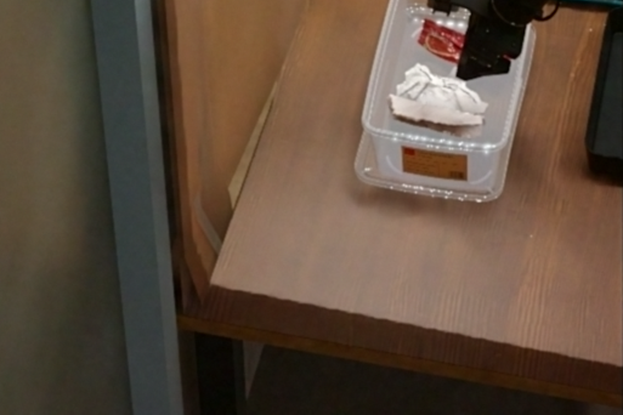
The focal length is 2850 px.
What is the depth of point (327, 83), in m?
3.77
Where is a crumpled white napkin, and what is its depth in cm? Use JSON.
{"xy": [408, 112], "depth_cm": 367.7}
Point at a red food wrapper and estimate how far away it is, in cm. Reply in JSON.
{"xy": [451, 44], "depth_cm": 377.5}
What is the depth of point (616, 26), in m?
3.80
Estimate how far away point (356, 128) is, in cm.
371.1
